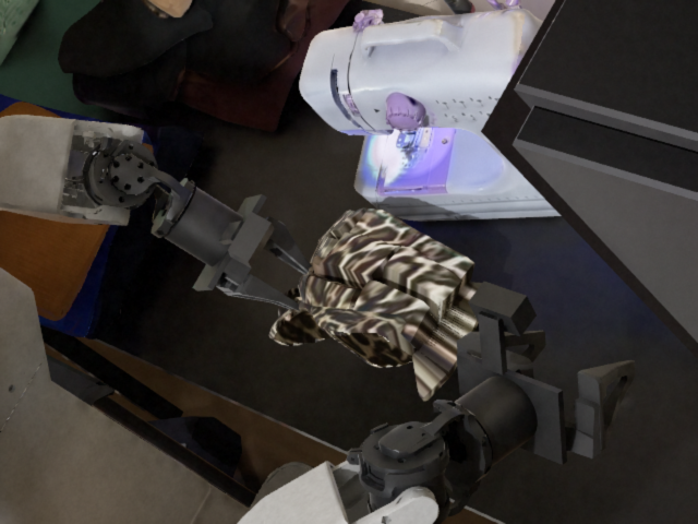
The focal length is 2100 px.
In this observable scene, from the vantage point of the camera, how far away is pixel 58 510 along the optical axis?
1995 mm

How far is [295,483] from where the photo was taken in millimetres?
1587

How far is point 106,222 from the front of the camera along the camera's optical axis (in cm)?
197.1

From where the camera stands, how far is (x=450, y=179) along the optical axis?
2.039m

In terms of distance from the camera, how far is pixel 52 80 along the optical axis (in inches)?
99.76

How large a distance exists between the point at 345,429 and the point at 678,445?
14.13 inches

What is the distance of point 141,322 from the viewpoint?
7.457 ft

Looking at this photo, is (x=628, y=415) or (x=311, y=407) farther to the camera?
(x=311, y=407)

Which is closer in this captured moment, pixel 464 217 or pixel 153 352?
pixel 464 217

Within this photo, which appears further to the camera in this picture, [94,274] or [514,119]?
[94,274]

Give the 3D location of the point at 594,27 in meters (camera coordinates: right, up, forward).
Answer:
(0.085, 0.081, 0.726)

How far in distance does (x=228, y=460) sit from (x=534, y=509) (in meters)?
1.202

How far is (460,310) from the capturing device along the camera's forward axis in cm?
197.8

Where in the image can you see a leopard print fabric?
[352, 300]

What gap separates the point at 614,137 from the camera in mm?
713

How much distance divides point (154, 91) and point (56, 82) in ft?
0.697

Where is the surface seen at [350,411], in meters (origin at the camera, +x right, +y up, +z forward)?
(0.002, -0.147, 2.068)

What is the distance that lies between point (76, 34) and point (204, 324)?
41.3 cm
